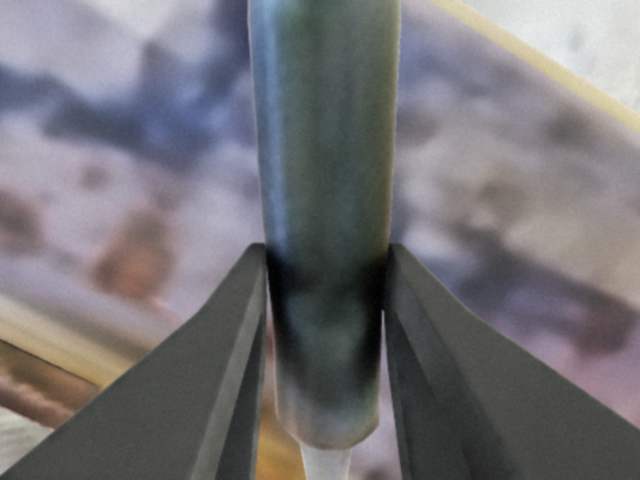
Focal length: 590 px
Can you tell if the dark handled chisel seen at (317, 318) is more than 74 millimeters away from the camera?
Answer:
Yes.
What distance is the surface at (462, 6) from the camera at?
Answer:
140 millimeters.
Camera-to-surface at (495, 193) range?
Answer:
150 millimeters.
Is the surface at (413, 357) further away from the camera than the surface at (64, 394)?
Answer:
No.
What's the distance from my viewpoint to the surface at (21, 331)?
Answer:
155 millimeters.
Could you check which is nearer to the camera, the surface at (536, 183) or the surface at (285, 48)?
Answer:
The surface at (285, 48).
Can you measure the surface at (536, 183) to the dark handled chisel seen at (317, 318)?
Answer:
71 millimeters.
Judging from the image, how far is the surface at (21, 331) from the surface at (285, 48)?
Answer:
108 millimeters.
